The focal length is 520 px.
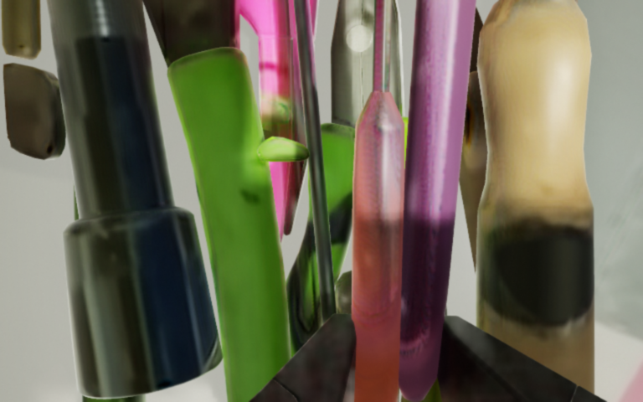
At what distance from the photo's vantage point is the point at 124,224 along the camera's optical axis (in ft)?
0.360

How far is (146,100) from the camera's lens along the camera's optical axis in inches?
4.73

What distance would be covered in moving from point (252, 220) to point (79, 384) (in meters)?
0.052

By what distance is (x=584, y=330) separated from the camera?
0.339ft

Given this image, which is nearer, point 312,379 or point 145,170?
point 312,379

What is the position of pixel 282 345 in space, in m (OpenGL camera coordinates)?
(-0.010, -0.035, -0.127)

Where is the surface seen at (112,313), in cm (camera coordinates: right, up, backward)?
(-4.3, -2.3, -10.8)

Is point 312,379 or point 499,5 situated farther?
point 499,5

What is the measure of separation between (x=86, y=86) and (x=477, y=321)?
3.92 inches

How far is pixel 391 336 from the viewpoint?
0.325ft

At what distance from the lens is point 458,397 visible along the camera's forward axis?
0.298 ft

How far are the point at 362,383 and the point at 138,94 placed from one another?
0.079m

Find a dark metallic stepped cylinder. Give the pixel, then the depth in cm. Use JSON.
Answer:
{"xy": [140, 234], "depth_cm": 11.1}

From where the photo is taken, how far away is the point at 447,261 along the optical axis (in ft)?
0.316

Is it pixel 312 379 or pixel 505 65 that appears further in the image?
pixel 505 65

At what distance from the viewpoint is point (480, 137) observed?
123mm

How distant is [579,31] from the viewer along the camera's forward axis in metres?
0.102

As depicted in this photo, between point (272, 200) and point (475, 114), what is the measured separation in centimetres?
5.3
